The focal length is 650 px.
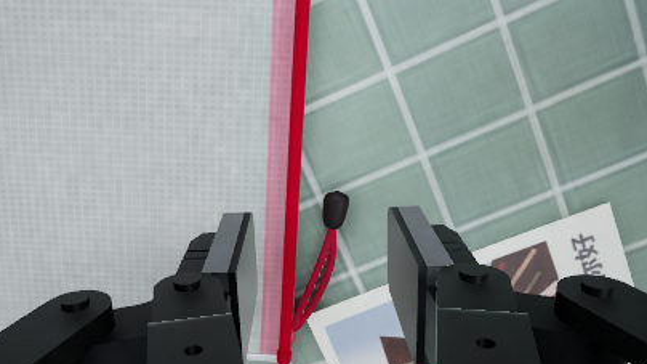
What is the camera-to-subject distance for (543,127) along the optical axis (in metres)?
0.286

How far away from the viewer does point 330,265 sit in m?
0.293

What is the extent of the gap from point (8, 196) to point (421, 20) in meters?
0.193

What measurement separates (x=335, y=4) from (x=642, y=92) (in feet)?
0.437

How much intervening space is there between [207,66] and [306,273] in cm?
10.4

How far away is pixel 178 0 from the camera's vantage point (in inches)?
10.15

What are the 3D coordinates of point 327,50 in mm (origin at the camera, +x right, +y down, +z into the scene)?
(1, -54, 271)

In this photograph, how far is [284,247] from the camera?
291 millimetres

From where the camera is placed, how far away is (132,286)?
0.962 ft

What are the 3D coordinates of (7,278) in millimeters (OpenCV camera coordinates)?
(-147, 45, 288)

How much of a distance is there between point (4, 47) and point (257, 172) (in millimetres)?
116

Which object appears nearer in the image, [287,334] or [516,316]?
[516,316]

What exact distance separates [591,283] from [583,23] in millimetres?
195

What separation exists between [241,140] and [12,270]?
0.124 metres

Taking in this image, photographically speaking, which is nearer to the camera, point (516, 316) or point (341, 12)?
point (516, 316)

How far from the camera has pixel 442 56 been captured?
0.275 metres

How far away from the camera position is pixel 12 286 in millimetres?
290

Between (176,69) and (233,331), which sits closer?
(233,331)

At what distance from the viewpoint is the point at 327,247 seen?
0.290 m

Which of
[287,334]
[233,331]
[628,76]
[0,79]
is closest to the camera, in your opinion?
[233,331]

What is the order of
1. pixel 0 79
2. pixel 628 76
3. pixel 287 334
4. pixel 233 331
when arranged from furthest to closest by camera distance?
pixel 287 334 > pixel 628 76 > pixel 0 79 > pixel 233 331

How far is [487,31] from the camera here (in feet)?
0.895

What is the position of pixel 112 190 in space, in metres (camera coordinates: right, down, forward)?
(-0.093, 0.003, 0.279)
